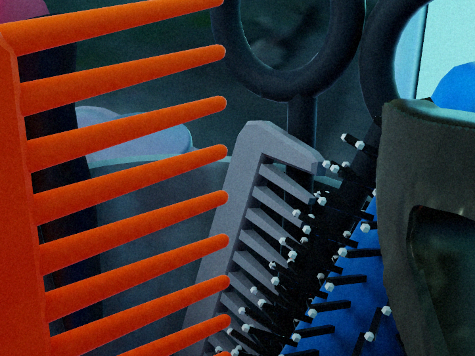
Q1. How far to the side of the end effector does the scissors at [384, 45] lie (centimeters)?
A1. right by 3.6

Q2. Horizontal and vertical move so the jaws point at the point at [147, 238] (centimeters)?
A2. left by 0.3, down by 5.3

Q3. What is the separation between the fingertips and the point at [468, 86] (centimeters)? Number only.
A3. 4.5

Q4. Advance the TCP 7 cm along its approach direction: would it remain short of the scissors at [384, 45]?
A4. no

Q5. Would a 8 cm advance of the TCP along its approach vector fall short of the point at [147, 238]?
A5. no

